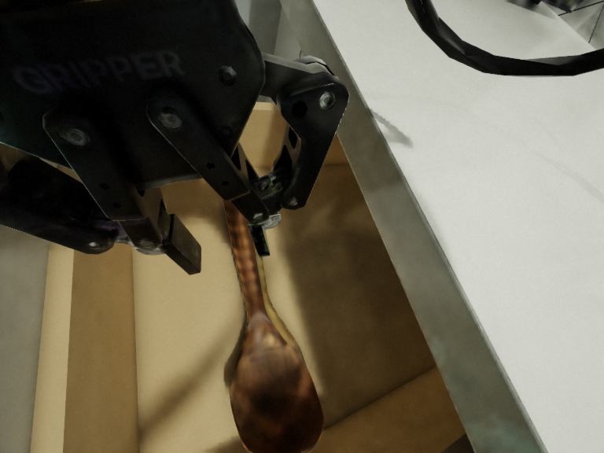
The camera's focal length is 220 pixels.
Camera distance of the spot at [539, 168]? Give it in millimetres. Digits only.
150

Camera distance of the dark brown wooden ladle seen at [268, 414]? Give it in millimetres. Digits only.
188

Camera distance of the spot at [353, 290]? Give it in millimetres. Digits only.
297

Camera distance of the spot at [381, 432]? Give it in millimetres. Digits only.
196

Camera distance of the spot at [432, 254]? Give it in millimetres. Digits only.
97

Camera distance of the spot at [529, 316]? Give it in millimetres. Digits only.
92

Between the dark brown wooden ladle seen at [268, 414] and the spot at [432, 254], what's the distance? Give it in millimetres. Digits only.
194

Determine the distance from the spot at [381, 432] to the spot at [539, 168]. Give it in millimetres. Digits only.
245

